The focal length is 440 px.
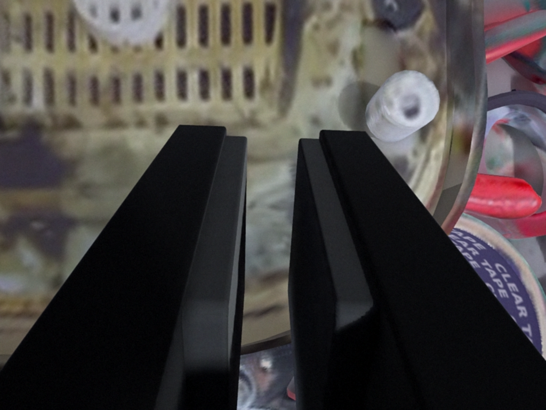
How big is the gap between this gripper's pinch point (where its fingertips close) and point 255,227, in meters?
0.064

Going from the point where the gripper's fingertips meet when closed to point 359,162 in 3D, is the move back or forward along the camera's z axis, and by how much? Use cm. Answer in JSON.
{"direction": "back", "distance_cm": 1.6}

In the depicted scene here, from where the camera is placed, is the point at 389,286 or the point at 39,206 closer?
the point at 389,286

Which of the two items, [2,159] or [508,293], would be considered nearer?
[2,159]

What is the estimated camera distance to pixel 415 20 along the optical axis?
0.429ft

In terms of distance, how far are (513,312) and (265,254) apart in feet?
0.377

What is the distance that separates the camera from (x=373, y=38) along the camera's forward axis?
0.129m

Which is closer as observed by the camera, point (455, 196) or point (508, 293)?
point (455, 196)

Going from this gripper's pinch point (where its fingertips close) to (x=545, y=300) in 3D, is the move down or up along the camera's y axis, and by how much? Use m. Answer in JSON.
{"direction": "down", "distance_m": 0.034}

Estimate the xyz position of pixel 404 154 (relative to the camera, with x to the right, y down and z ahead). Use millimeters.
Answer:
(39, -15, 130)

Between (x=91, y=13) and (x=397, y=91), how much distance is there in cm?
9.3

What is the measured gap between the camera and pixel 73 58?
0.131 meters

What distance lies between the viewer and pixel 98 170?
130 mm

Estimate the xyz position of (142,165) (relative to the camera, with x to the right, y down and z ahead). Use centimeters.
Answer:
(-3.8, -1.2, 12.9)

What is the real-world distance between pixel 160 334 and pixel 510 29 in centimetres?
19.3

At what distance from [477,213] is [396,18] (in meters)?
0.084

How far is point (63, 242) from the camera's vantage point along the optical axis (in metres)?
0.134

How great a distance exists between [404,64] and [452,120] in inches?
0.88

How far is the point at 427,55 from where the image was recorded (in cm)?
13.1

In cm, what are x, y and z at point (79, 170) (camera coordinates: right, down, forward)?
(-5.7, -1.0, 13.0)

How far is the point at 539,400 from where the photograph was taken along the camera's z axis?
0.022 meters

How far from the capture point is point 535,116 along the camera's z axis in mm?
189

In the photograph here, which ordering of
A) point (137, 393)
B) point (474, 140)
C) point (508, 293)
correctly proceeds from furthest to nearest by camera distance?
1. point (508, 293)
2. point (474, 140)
3. point (137, 393)

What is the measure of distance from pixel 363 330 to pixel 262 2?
0.122 meters

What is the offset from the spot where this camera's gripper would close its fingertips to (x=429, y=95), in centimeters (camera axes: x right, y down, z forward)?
(4.0, -3.0, 4.3)

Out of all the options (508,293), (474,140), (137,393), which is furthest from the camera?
(508,293)

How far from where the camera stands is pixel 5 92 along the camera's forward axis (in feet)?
0.432
